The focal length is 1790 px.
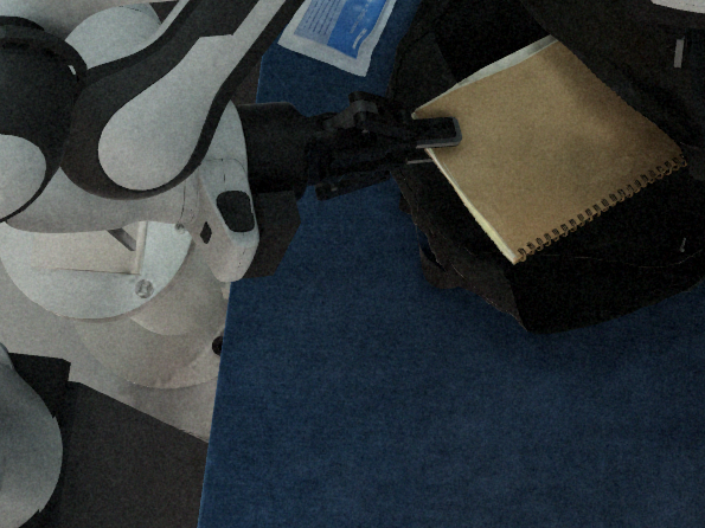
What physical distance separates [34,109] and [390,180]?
26.08 inches

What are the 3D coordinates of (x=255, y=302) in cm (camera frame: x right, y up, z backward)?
(-8.0, -3.2, -148.4)

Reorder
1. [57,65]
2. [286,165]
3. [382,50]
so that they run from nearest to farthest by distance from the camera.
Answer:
[57,65]
[286,165]
[382,50]

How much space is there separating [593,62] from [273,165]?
0.862 ft

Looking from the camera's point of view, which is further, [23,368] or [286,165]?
[23,368]

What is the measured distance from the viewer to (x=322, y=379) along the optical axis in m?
1.466

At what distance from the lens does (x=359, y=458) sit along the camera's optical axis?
1.452 meters

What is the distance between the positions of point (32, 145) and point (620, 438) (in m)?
0.708

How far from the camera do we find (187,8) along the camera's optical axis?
43.81 inches

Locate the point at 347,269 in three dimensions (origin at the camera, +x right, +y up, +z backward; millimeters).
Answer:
(-4, -4, -1481)

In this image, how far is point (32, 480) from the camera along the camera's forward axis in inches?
55.77

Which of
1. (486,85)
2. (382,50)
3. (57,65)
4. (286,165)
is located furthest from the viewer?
(382,50)

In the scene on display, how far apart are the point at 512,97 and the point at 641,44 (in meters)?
0.115

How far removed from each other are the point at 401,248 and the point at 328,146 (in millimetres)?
203

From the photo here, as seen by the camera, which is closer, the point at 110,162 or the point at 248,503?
the point at 110,162

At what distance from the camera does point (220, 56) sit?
1125 mm

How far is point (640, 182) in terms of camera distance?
1375 millimetres

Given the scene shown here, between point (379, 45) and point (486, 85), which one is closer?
point (486, 85)

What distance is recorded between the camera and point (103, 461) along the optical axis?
1.597m

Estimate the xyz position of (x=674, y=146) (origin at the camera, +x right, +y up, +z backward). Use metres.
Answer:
(0.252, 0.092, -1.401)

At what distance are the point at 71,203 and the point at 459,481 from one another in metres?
0.409

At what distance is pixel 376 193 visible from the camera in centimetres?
149.0

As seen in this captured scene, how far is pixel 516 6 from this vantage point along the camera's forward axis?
1.505m
